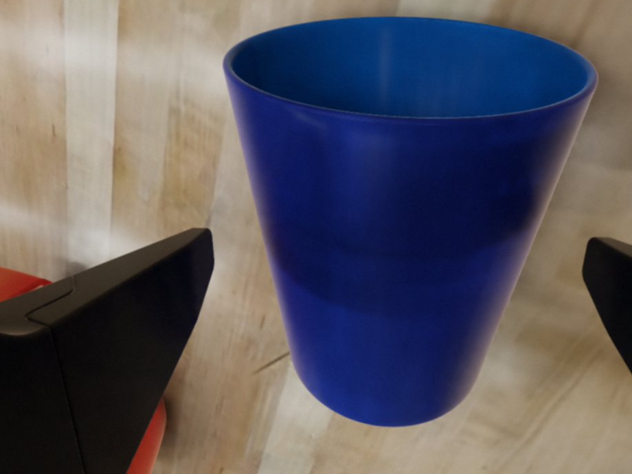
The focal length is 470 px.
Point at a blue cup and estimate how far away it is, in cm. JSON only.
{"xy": [463, 126], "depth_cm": 7.5}
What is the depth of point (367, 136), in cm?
7.7
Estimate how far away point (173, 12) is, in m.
0.174
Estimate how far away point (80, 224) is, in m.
0.237
